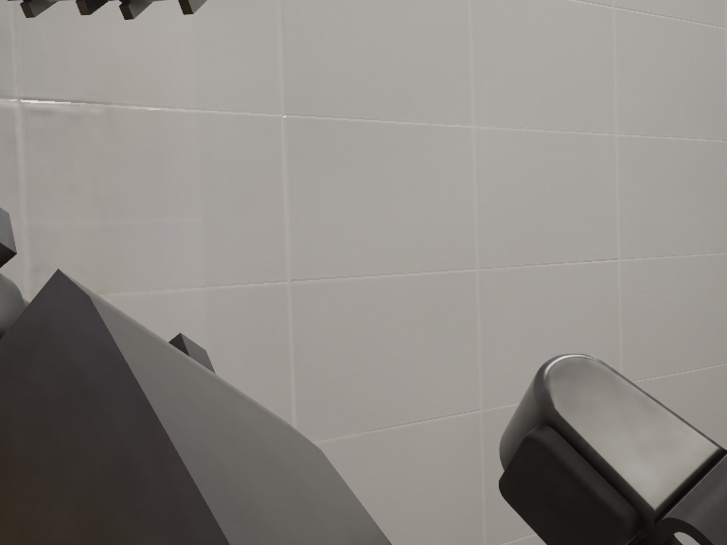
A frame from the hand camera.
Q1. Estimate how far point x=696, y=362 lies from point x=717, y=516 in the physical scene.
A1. Just about 1484 millimetres.

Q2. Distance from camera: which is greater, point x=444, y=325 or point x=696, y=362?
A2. Point x=696, y=362, by depth.

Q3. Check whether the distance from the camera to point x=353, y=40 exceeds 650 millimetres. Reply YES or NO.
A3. YES

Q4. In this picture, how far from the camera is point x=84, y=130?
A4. The camera is 872 millimetres from point x=84, y=130.

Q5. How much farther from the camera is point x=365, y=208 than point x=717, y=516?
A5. Point x=365, y=208 is 976 millimetres farther back.

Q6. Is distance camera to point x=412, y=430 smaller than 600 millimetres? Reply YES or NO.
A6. NO

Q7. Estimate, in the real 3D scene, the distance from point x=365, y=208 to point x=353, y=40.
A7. roughly 215 millimetres

